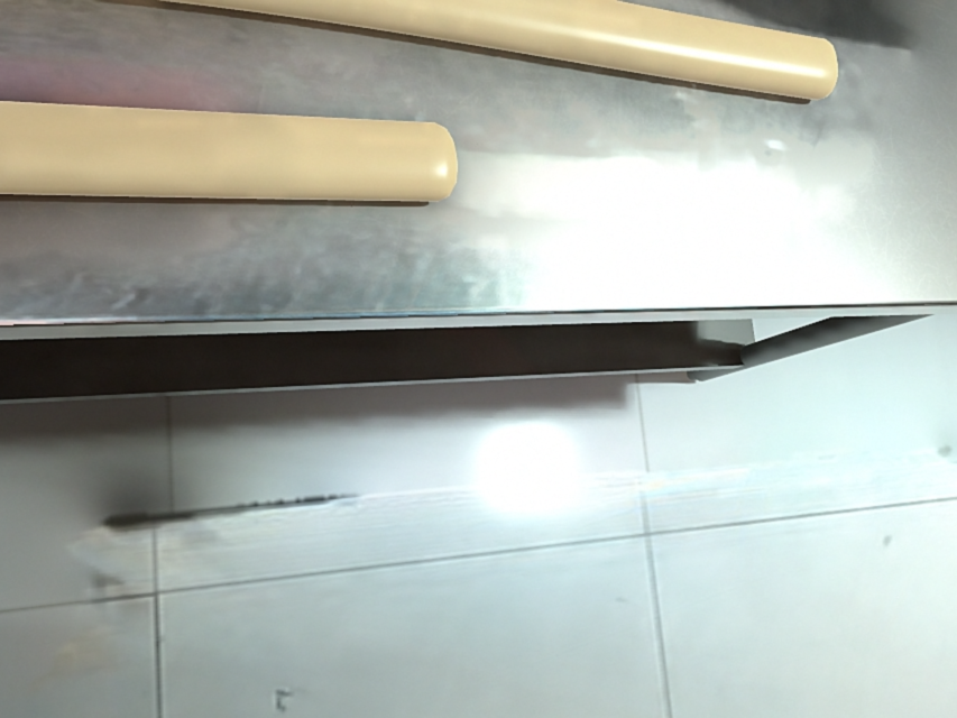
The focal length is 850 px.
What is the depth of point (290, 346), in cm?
117.1
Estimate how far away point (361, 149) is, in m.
0.578
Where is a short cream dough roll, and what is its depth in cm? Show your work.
Position in the image: (91, 153)
Opposite edges: (196, 197), (198, 111)
Size in the image = sqrt((198 - 196)^2 + (197 - 111)^2) = 86 px
Real size: about 5.6 cm
Depth = focal length * real size / size in the image = 850 * 5.6 / 86 = 55.3 cm
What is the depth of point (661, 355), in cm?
136.1
